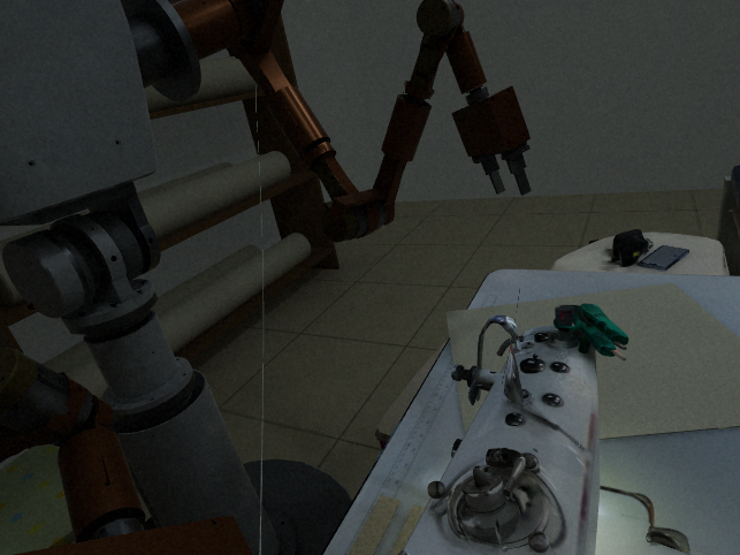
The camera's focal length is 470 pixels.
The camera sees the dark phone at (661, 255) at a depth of 121.8 cm.
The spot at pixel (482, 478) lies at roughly 22.1 cm from the camera.
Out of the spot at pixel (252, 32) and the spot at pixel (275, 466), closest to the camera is the spot at pixel (252, 32).
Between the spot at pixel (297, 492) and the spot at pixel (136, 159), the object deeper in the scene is the spot at pixel (297, 492).
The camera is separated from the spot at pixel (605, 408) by 56.8 cm.
